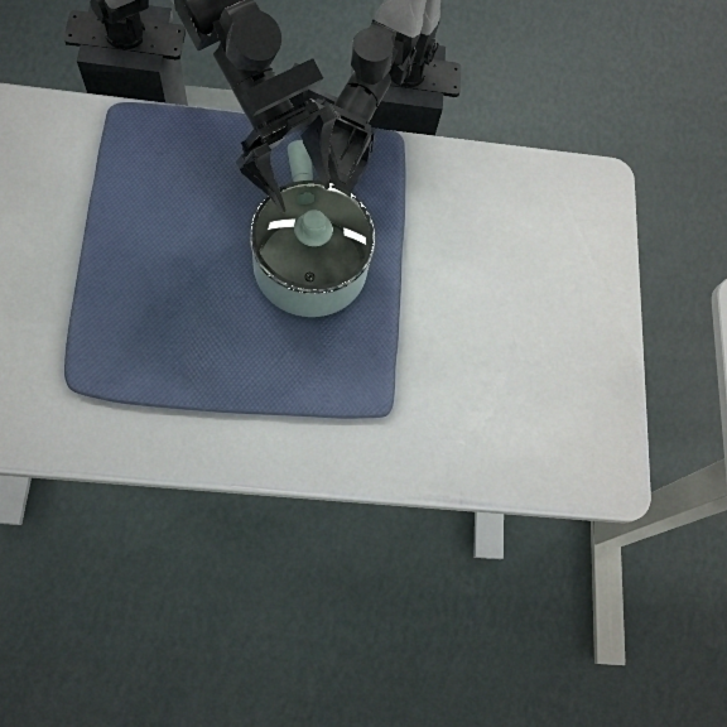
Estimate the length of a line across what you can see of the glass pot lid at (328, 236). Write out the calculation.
Real size ≈ 16.8 cm
Opposite edges: (250, 236), (374, 236)
Size in the image = 374 - 250 = 124 px
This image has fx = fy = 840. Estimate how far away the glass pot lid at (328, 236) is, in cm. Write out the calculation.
Depth = focal length × real size / size in the image = 840 × 16.8 / 124 = 113.8 cm
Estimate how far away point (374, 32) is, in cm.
118.5
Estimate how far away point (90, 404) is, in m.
1.134
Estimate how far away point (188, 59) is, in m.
2.229
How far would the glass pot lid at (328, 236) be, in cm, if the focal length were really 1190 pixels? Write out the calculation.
Depth = focal length × real size / size in the image = 1190 × 16.8 / 124 = 161.2 cm
